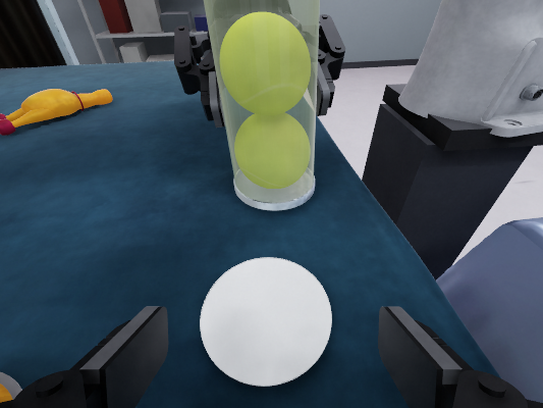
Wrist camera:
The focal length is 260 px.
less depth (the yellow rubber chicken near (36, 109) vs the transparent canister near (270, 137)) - The transparent canister
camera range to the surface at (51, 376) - 62 millimetres
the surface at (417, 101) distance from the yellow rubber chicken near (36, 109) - 492 millimetres
